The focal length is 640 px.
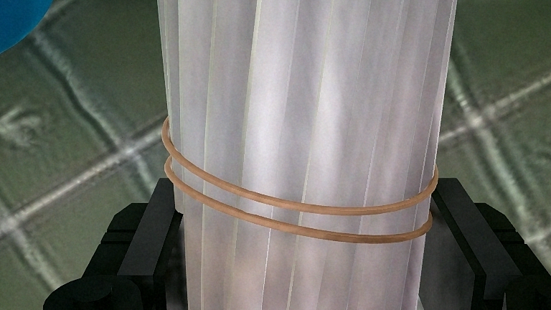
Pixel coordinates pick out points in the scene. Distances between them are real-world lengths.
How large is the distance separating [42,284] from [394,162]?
167mm

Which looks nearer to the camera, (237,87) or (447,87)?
(237,87)

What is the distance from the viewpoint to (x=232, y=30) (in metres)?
0.085

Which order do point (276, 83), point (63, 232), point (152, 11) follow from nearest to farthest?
point (276, 83), point (152, 11), point (63, 232)

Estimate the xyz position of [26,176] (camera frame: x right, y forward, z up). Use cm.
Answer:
(-8.2, 20.8, -0.7)

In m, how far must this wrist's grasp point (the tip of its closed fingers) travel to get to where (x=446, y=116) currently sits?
0.094

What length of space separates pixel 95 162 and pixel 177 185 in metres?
0.116

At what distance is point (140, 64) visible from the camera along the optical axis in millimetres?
194

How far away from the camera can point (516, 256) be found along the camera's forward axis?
0.100m

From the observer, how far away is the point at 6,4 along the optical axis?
141mm

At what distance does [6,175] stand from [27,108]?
0.025 metres

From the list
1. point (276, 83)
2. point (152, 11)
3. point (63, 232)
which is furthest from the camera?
point (63, 232)

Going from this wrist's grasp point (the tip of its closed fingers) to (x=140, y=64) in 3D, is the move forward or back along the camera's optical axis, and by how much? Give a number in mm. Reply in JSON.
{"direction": "forward", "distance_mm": 72}

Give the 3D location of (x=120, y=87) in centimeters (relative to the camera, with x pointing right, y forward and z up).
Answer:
(-4.8, 19.7, 2.1)

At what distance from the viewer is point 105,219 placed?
0.695 ft

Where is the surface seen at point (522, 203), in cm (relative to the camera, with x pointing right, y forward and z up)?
(8.2, 21.0, -1.6)

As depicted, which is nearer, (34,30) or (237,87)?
(237,87)

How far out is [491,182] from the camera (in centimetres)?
20.6

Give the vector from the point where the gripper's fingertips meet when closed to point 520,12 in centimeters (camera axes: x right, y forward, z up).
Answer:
(6.6, 6.5, 5.7)

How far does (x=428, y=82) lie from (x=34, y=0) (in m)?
0.098

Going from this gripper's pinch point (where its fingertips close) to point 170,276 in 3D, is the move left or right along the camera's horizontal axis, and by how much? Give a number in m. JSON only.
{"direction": "left", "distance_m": 0.022}

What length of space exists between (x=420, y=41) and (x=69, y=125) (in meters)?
0.142

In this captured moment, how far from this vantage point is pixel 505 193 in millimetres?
208

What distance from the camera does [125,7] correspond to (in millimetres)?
187

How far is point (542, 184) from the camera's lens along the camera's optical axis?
20.7 centimetres

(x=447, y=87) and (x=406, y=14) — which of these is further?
(x=447, y=87)
